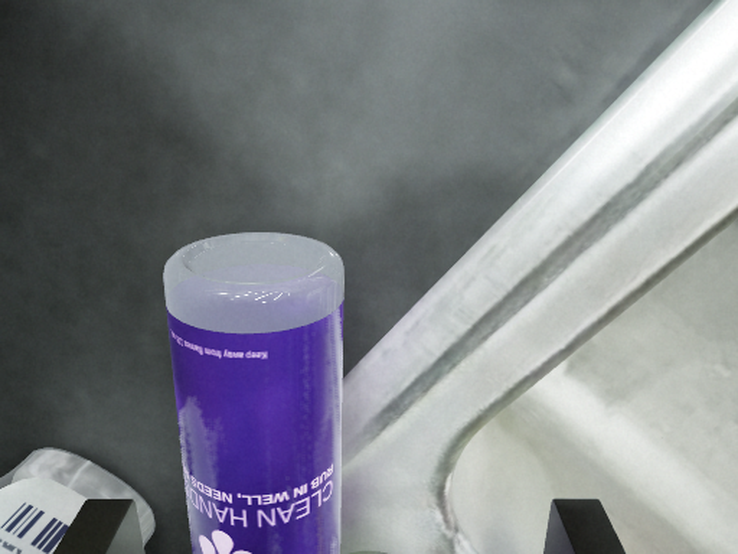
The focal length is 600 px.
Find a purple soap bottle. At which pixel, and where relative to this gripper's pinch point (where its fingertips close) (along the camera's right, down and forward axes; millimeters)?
(283, 426), offset (-18, -2, 52)

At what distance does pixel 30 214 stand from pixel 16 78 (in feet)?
0.144

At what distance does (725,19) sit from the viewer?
136 millimetres

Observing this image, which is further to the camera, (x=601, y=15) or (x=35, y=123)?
(x=35, y=123)

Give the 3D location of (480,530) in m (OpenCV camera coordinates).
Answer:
(0.044, 0.099, 0.235)

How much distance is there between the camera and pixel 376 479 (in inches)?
8.43

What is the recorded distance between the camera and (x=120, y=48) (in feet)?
0.561

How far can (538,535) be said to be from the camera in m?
0.257

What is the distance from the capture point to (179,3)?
0.533ft

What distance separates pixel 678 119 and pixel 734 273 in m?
0.182

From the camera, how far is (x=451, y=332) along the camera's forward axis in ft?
0.593

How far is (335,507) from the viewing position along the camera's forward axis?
18.2 cm

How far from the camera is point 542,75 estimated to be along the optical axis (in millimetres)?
151

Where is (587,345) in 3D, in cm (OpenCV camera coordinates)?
(11.7, 3.7, 32.1)

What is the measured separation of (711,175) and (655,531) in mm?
243

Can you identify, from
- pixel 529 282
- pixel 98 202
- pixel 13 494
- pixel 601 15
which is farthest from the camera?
pixel 13 494

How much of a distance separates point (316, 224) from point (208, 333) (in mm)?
52

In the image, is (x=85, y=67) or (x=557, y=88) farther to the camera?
(x=85, y=67)
